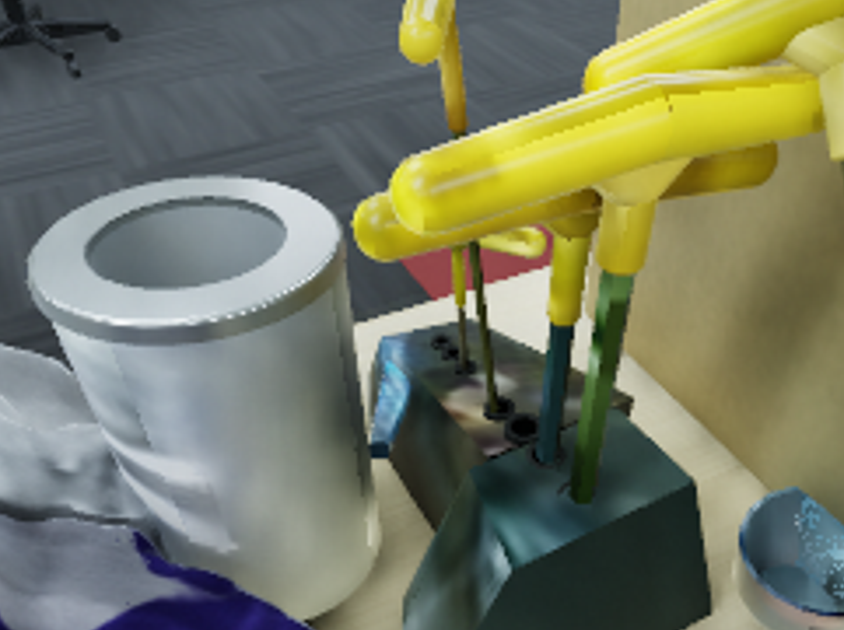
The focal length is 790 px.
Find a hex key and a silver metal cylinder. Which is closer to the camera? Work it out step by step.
Hex key: pixel (642, 159), depth ≈ 18.5 cm
Silver metal cylinder: pixel (271, 456), depth ≈ 25.9 cm
Depths: 18.5 < 25.9
Answer: hex key
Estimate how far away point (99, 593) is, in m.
0.23
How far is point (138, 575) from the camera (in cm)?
24.8
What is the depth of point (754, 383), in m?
0.35
